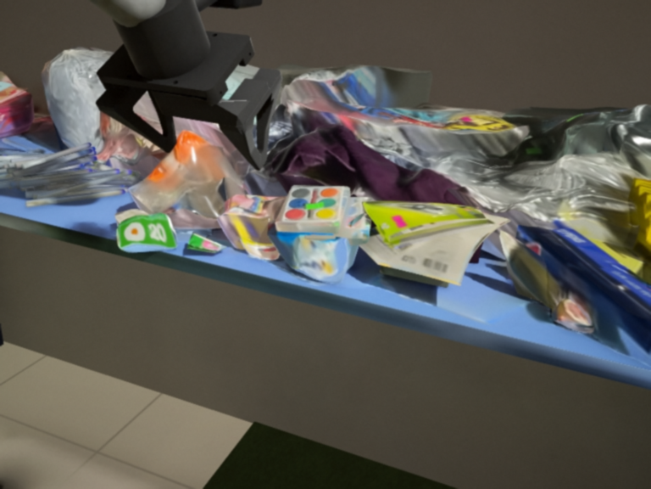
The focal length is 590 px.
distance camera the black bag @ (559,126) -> roughly 844 millimeters
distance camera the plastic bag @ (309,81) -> roughly 925 millimeters
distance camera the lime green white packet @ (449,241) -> roughly 664 millimeters
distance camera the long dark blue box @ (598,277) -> roughly 621 millimeters
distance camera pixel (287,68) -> roughly 1120 millimeters
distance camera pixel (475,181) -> roughly 801 millimeters
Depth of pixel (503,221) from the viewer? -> roughly 693 millimeters
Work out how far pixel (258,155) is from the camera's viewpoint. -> roughly 476 millimeters
